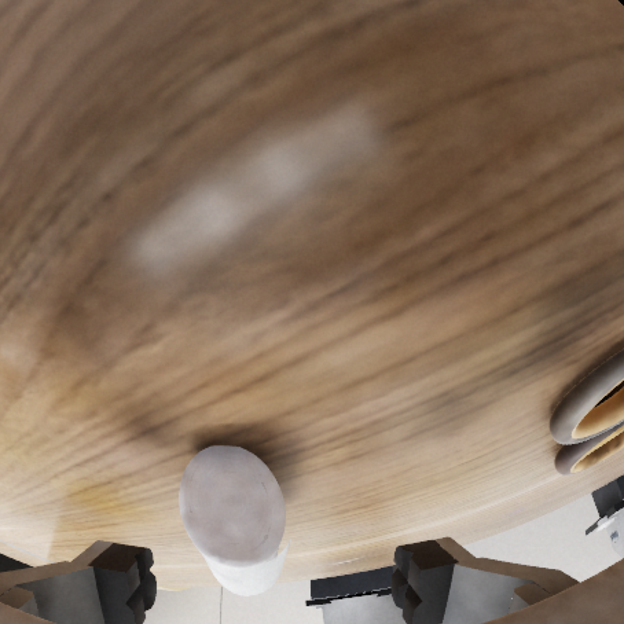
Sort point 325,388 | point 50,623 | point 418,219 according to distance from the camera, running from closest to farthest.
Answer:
1. point 50,623
2. point 418,219
3. point 325,388

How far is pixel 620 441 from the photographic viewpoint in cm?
10.6

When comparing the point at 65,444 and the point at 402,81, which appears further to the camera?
the point at 65,444

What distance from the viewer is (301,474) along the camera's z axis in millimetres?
99

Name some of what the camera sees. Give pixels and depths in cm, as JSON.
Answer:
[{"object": "white cylinder", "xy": [241, 499], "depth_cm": 7.4}]

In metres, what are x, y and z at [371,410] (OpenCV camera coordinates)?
(0.015, 0.023, 0.080)

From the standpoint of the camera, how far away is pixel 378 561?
0.692ft

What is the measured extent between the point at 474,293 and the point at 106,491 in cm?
13.8

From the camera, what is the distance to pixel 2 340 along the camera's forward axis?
55 millimetres

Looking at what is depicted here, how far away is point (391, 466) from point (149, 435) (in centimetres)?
7.4

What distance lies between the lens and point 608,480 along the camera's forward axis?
180 millimetres

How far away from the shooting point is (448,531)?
17.2 cm

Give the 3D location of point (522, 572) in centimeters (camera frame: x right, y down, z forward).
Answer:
(4.5, 4.9, 4.7)

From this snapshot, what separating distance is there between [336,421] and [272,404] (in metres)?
0.017

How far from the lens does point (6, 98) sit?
0.029 metres

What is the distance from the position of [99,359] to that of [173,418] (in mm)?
24

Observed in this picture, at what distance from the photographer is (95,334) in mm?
58

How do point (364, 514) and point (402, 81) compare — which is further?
point (364, 514)
